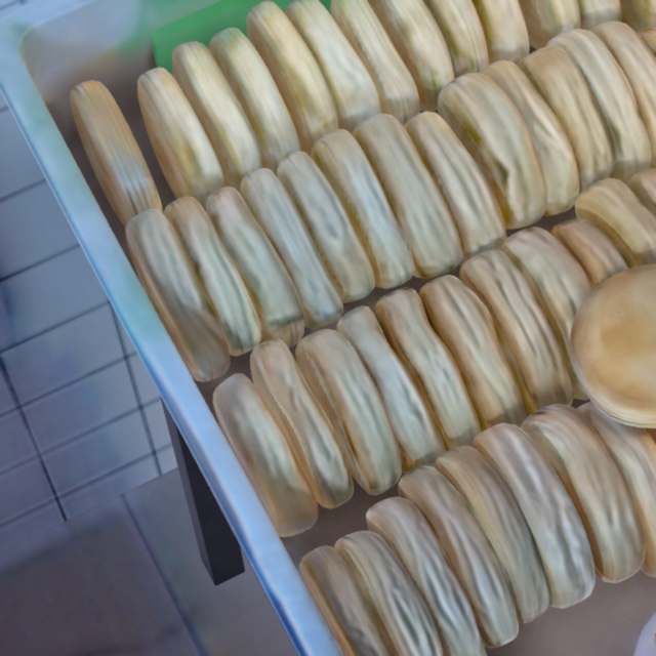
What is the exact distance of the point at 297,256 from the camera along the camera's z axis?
3.637ft

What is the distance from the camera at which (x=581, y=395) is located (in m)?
1.113

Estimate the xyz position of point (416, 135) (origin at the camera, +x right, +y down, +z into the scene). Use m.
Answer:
(0.051, -0.110, 1.143)

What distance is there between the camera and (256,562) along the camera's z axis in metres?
0.995

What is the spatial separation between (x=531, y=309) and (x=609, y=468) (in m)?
0.107

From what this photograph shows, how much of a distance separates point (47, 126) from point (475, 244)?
0.250 metres

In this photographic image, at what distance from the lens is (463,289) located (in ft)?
3.579

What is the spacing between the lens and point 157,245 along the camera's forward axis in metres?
1.099

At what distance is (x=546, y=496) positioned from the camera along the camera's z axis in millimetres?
1019

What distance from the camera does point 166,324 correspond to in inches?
44.45

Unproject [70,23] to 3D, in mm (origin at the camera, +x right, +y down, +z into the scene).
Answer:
(-150, -178, 1163)

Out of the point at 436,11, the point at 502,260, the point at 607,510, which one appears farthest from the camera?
the point at 436,11

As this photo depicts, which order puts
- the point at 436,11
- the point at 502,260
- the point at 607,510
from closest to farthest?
the point at 607,510 < the point at 502,260 < the point at 436,11

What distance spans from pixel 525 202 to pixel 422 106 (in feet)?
0.361

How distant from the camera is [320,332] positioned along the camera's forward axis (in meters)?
1.089

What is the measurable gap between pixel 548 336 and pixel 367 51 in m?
0.215

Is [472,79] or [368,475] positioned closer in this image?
[368,475]

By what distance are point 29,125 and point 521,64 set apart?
0.947 feet

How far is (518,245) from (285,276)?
0.130m

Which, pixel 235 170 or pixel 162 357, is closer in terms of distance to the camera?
pixel 162 357

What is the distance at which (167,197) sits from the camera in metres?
1.218

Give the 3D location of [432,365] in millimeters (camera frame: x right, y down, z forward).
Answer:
(56, 20, 1071)
